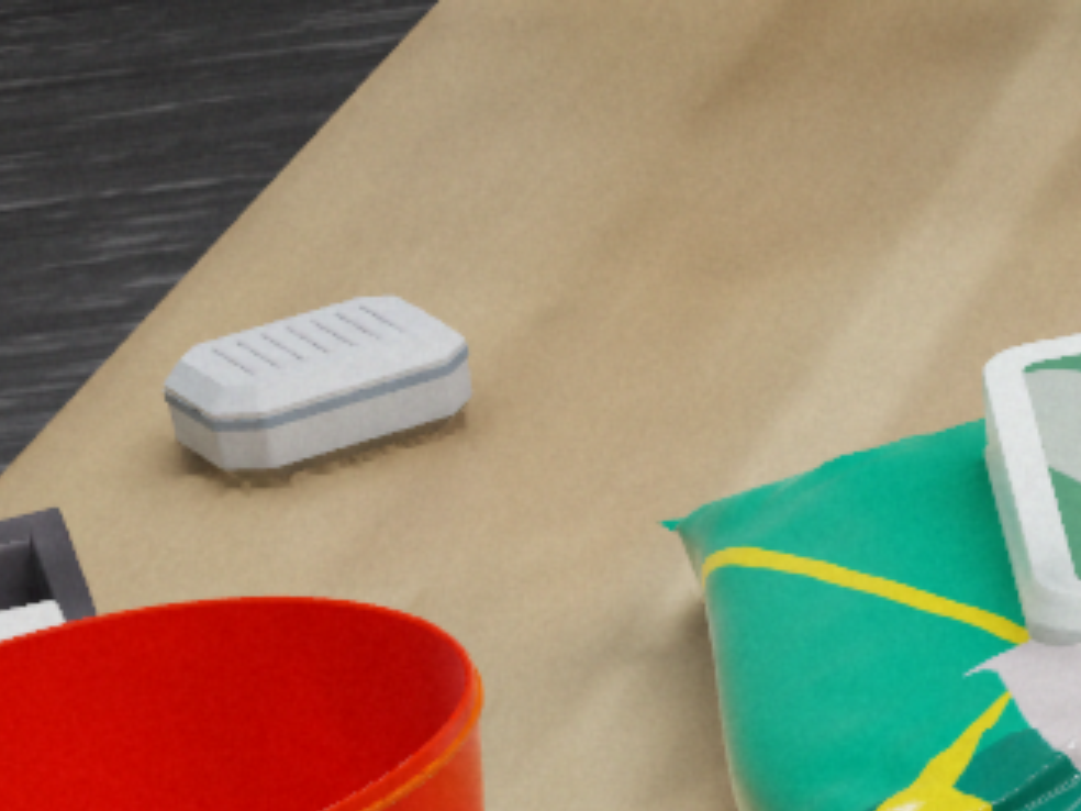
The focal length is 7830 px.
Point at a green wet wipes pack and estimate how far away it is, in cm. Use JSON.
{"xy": [911, 763], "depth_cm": 141.3}
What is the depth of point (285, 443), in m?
1.718
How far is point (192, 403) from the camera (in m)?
1.728
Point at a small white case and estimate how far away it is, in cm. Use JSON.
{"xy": [278, 370], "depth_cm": 172.2}
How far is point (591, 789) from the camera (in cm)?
152.2
